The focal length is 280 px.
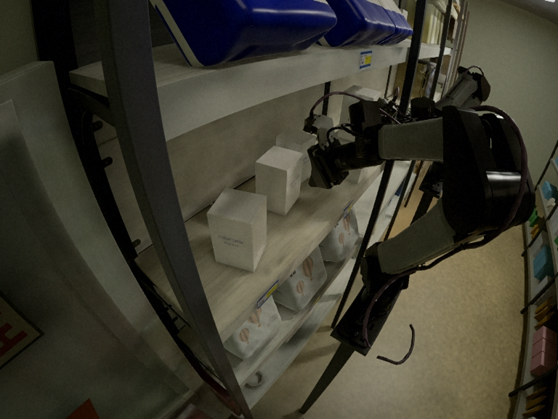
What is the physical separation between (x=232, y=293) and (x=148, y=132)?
440 millimetres

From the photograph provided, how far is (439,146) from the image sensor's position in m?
0.272

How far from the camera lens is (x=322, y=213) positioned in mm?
767

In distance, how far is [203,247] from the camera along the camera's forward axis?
2.148 feet

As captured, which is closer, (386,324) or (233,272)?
(233,272)

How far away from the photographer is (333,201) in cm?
80.9

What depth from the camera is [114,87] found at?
0.156 meters

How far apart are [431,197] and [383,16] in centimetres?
69.3

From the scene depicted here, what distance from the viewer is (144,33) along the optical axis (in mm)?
146

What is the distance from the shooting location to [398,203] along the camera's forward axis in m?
2.058

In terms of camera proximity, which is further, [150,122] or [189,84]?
[189,84]

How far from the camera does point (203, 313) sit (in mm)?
354

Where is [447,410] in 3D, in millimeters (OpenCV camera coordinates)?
(1160, 1379, 1310)

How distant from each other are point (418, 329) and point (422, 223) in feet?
6.518

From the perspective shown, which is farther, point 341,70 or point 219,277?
point 219,277

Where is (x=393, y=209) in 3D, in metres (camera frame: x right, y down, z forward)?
(0.980, 0.003, 2.250)

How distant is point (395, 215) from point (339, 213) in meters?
1.554
